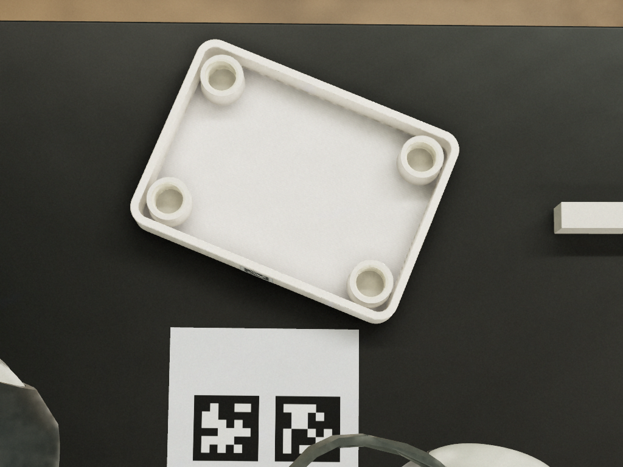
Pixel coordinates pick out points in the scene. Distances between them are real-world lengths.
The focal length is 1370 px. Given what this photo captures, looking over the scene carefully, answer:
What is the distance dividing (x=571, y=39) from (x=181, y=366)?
1.287ft

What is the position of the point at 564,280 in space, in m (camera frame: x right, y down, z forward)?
(0.191, 0.036, 1.034)

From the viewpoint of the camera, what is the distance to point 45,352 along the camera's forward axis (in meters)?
1.02

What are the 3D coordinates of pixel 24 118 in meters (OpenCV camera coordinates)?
(-0.219, -0.088, 1.043)

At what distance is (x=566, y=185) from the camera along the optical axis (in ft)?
3.43

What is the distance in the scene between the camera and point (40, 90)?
104.6cm

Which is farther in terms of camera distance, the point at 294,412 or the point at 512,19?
the point at 512,19

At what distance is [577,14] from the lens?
183.2 cm

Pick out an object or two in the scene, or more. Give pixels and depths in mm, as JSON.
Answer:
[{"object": "white tabletop", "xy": [322, 217], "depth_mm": 1030}]

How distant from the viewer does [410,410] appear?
101.6 cm

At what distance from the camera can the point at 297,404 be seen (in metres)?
1.01

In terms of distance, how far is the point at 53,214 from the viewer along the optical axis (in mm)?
1032

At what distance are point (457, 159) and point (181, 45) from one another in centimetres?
23.0

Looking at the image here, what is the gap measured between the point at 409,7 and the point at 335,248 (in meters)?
0.87

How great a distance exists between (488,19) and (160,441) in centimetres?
99.4

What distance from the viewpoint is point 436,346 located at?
1.02 meters

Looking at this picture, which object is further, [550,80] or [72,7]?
[72,7]
